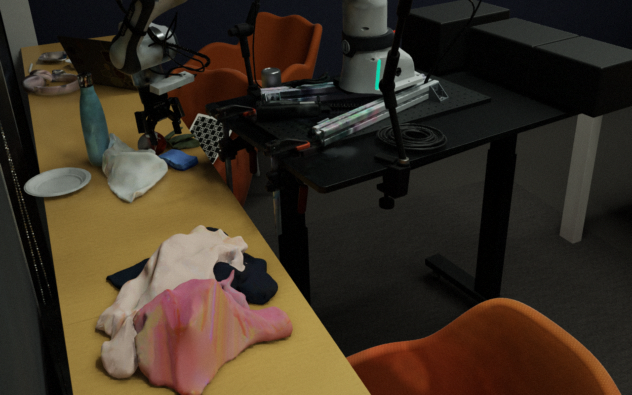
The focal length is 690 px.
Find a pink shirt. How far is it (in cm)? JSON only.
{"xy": [202, 328], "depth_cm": 121.2}
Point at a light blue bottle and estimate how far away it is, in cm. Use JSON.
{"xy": [97, 143], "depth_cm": 194.4}
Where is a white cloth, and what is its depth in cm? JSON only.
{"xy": [126, 163], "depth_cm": 187.1}
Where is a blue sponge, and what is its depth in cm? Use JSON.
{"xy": [181, 163], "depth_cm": 192.7}
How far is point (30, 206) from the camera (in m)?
2.446
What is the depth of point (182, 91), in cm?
260.5
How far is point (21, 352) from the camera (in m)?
1.021
